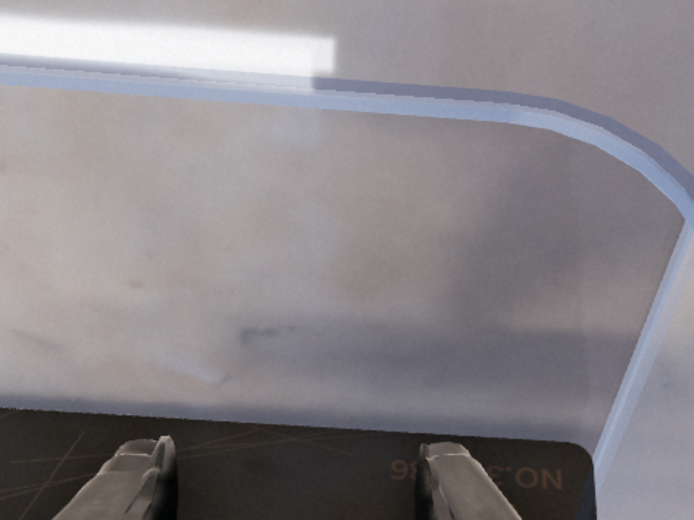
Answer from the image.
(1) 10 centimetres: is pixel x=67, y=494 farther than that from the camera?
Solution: Yes.
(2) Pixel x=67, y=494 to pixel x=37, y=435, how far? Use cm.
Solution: 1.0
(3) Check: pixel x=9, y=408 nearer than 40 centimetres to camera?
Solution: Yes.
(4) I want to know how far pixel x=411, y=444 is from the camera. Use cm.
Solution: 16.7
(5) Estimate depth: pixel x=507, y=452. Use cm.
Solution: 16.7
